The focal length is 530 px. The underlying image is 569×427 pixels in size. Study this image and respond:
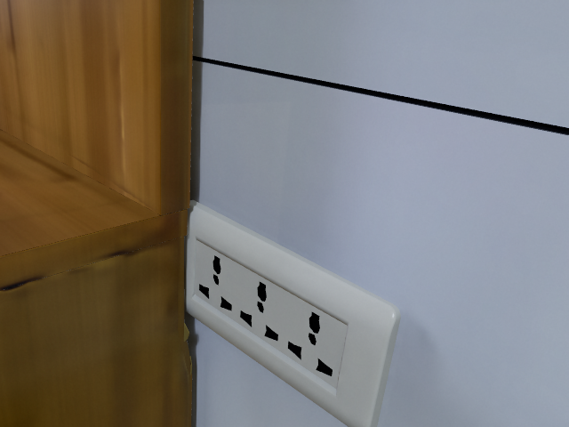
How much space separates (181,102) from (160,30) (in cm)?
3.8

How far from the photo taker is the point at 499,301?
198 mm

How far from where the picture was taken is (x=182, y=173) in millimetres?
295

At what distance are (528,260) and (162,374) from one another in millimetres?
233

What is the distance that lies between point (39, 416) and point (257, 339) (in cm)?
11.9

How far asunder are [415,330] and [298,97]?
116mm

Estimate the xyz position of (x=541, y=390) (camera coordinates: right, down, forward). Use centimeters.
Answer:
(9.4, 6.4, 19.4)

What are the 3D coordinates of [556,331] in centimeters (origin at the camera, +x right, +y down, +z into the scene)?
(9.5, 4.1, 18.6)

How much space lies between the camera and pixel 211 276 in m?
0.308

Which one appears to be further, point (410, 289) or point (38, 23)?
point (38, 23)

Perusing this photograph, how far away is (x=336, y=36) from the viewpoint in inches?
8.82

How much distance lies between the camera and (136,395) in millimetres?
322

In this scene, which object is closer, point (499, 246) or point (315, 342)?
point (499, 246)

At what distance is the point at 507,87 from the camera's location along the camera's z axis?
0.591 ft

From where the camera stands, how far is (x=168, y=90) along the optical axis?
272mm

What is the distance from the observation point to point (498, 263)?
0.195 meters

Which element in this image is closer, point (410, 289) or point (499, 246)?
point (499, 246)

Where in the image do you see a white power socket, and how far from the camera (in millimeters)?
(241, 286), 291 millimeters
